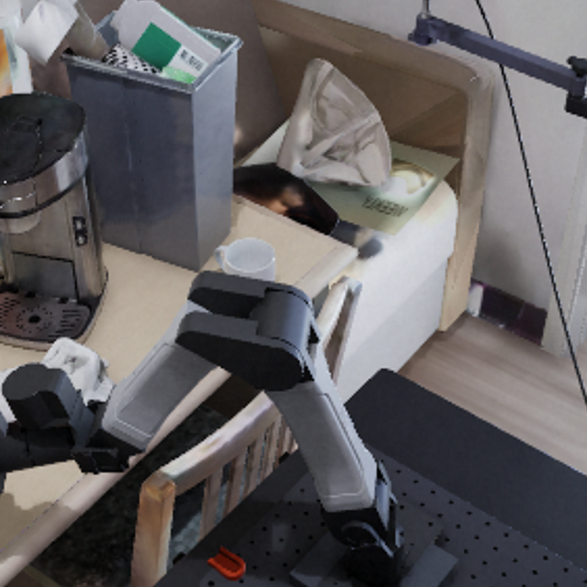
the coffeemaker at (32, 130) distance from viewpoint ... 1.55 m
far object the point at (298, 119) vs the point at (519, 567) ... The point at (298, 119)
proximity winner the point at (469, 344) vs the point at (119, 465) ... The point at (119, 465)
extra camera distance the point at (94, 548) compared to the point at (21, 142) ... 0.26 m
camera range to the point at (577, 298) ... 2.67 m
